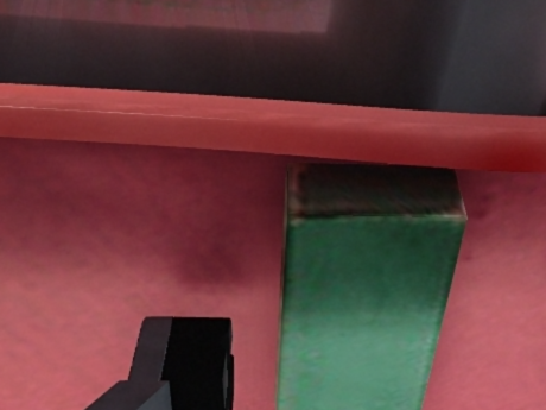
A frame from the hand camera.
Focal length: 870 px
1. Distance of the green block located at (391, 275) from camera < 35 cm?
Yes
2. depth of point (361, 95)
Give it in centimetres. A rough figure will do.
22 cm
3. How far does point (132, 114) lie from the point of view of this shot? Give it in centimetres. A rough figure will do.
12 cm
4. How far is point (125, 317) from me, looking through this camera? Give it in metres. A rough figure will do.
0.17 m
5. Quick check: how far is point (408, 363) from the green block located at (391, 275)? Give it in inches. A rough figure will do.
1 in
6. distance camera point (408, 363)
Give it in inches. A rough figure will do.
6 in
